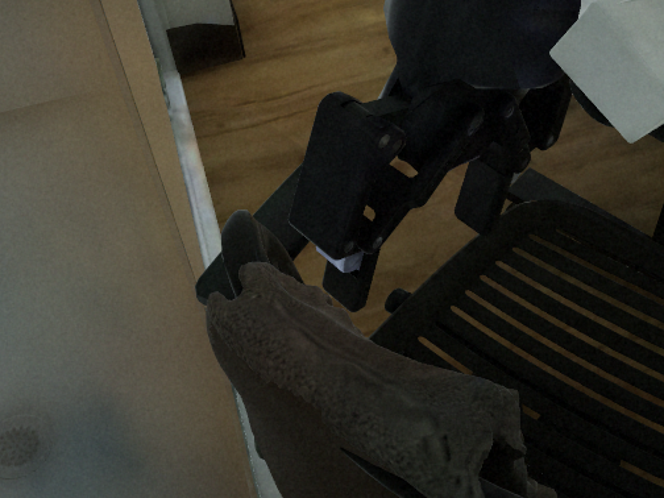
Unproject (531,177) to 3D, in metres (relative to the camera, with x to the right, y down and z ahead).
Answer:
(0.345, -0.124, 1.604)

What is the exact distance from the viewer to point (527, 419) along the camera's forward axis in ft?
3.067

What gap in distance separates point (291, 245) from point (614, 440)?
0.397 meters

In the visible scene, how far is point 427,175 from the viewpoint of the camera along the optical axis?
362mm

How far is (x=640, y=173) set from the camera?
170.5 cm

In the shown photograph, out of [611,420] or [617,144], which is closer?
[611,420]

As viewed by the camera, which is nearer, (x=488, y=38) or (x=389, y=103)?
(x=488, y=38)

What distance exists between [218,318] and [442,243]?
1170mm

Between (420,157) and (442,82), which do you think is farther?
(420,157)

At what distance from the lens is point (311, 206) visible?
1.157ft

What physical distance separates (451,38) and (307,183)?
0.075 m

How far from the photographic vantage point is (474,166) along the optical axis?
445 millimetres

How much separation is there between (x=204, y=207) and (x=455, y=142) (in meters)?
1.388

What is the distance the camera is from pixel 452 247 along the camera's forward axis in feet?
5.367

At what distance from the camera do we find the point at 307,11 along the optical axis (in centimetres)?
205.5

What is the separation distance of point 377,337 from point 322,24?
3.987ft

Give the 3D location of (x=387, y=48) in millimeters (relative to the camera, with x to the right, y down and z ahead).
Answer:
(118, -421, 1963)

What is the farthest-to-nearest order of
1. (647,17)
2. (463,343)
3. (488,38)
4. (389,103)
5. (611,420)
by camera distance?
(463,343) → (611,420) → (389,103) → (488,38) → (647,17)

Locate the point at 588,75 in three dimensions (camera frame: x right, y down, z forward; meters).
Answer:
(0.073, -0.049, 0.265)

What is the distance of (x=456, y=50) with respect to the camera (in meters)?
0.328

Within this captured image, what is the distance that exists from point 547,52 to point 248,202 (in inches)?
56.11

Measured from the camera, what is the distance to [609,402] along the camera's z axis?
143.0cm

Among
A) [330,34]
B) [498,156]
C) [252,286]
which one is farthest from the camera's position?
[330,34]
